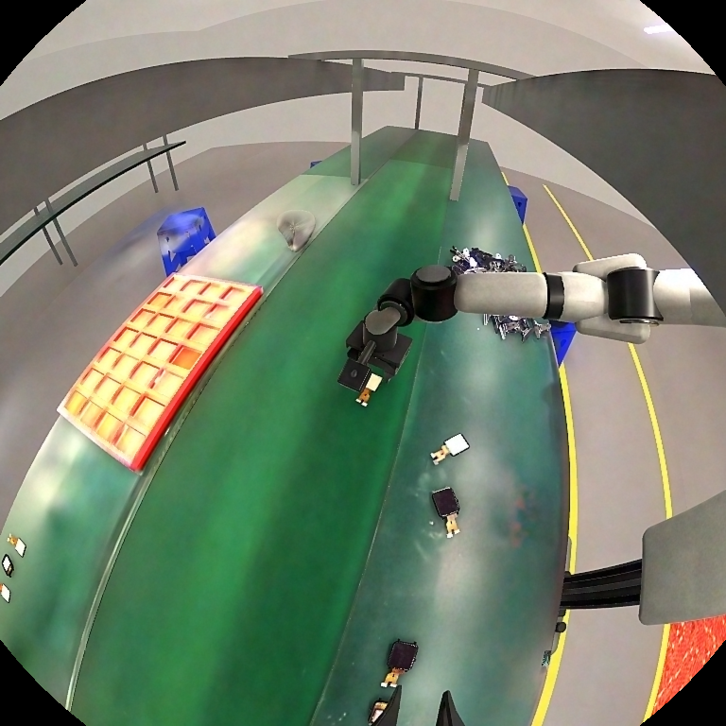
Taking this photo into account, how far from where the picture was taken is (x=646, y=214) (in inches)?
8.00

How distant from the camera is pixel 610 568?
44.6 centimetres

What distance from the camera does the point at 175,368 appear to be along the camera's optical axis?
58.9 centimetres

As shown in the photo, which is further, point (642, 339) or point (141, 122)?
point (141, 122)

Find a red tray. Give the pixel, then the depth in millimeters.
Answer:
(152, 380), 566 millimeters

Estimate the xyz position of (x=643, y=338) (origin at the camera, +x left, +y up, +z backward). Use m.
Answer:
(-0.349, 0.030, -0.281)

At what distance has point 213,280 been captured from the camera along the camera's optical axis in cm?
78.3

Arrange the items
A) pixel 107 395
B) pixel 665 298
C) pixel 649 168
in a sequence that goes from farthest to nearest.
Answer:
pixel 107 395 > pixel 665 298 > pixel 649 168

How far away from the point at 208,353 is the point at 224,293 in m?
0.205

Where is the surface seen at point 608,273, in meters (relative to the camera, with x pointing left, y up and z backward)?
(-0.316, 0.115, -0.308)

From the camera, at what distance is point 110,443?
465 mm

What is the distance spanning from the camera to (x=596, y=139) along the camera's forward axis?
29.2 cm

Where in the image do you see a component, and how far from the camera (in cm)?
[451,445], 52.8 cm

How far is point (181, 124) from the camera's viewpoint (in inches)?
19.58

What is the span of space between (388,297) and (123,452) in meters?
0.567

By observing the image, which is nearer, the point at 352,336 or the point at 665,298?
the point at 665,298

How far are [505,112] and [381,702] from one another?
1929 mm

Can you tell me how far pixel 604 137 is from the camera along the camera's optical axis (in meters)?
0.266

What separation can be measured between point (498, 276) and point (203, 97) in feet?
2.639
